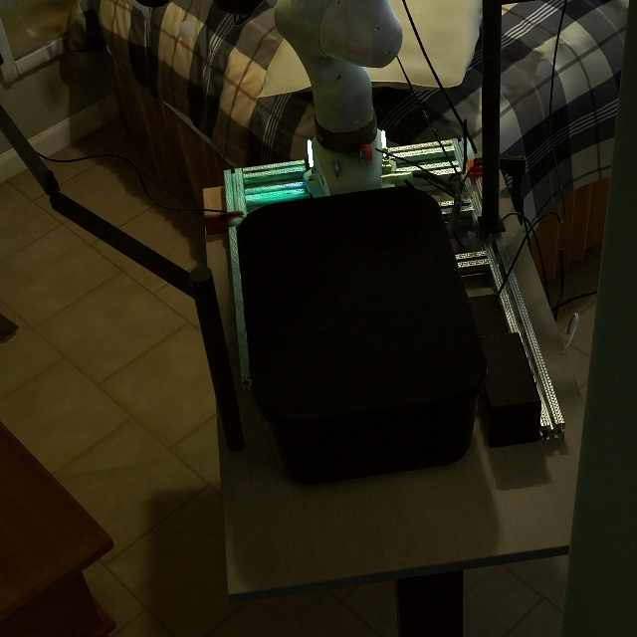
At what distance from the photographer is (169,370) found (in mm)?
3099

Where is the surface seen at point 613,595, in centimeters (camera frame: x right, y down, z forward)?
(24.9, 23.4, 100.0)

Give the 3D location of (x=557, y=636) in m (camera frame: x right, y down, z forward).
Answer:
(0.499, 0.662, 2.468)

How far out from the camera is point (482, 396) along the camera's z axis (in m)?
1.901

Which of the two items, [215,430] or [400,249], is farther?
[215,430]

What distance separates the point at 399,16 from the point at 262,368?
1201 millimetres

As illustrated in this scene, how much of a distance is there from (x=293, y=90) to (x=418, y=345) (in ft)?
3.212

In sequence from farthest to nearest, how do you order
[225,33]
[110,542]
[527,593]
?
[225,33] > [527,593] > [110,542]

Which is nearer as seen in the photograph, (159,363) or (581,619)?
(581,619)

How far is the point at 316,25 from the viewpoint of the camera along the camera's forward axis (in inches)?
82.58

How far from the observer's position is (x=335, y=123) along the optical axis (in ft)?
7.294

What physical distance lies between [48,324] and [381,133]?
1.333m

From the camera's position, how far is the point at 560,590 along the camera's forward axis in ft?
8.343

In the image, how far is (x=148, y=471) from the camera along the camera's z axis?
2871 millimetres

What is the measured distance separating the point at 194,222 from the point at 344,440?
71.84 inches

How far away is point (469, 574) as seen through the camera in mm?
2590

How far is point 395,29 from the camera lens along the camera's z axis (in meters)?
2.065
